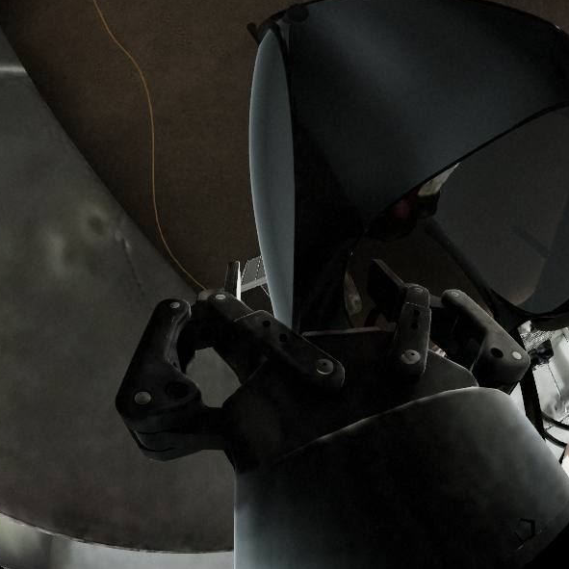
Pixel <410, 223> is how far from pixel <423, 495>, in inches? That's roughly 18 inches.
what is distance between pixel <431, 334> and pixel <297, 386>
Measure in inches. Roughly 3 inches.
distance from camera to pixel <198, 23>, in inches? Around 16 inches.
Distance of pixel <198, 23> relative to pixel <86, 349>, in inches? That's roughly 27 inches.
Which one is less deep in the scene, pixel <410, 223> or pixel <52, 297>? Pixel <52, 297> is closest.
Pixel <86, 349> is how far from the camera, in inches? About 14 inches from the camera.
